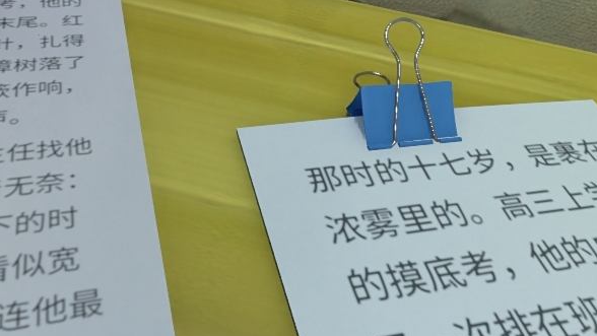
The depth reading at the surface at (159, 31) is 27.1 cm.
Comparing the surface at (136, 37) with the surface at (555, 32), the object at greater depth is the surface at (555, 32).
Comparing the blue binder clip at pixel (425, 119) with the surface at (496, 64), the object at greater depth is the surface at (496, 64).
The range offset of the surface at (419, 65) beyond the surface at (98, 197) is 11.0 cm.
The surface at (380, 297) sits 17.6 cm from the camera.
